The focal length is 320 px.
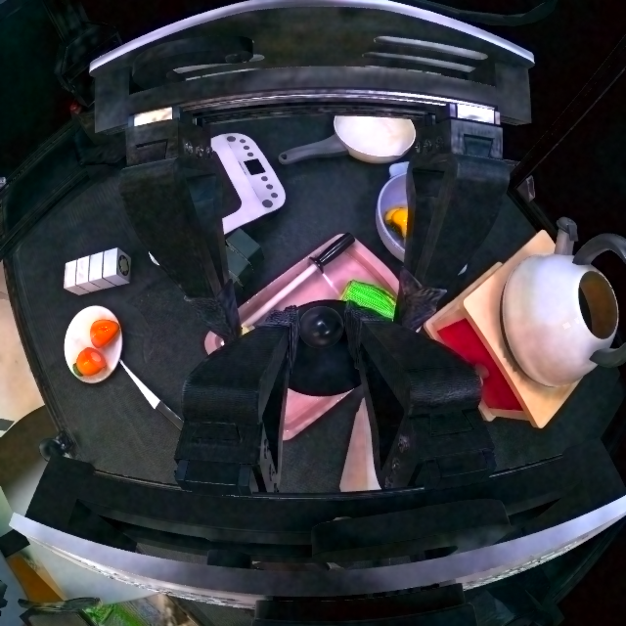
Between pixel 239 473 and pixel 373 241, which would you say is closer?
pixel 239 473

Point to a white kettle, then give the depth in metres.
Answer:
(566, 295), 0.190 metres

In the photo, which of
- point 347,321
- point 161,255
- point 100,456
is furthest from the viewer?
point 100,456

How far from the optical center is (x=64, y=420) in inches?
12.89

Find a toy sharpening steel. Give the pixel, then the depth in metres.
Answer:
[326, 256], 0.354 metres

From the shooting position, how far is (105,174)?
1.290 ft

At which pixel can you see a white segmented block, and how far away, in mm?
(81,276), 332 mm

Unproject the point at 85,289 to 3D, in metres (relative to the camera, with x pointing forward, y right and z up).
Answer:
(0.350, -0.301, 0.032)

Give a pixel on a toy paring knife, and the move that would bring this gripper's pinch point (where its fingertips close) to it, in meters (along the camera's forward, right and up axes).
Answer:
(157,405), offset (0.177, -0.180, -0.106)

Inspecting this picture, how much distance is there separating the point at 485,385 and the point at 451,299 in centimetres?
11.5

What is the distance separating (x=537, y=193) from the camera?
38.0 cm

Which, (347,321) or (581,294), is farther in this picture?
(581,294)

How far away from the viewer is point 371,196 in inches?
15.77

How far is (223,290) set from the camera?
4.71 inches

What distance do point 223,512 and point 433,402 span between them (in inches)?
2.07

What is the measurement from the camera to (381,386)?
11.3 cm

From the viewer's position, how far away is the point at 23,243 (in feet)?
1.256

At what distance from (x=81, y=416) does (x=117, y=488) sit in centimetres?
38.9

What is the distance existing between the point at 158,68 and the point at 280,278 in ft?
0.968

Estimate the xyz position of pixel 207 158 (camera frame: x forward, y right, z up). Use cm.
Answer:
(11.2, -4.1, 6.1)

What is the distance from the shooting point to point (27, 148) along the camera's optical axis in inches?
15.55
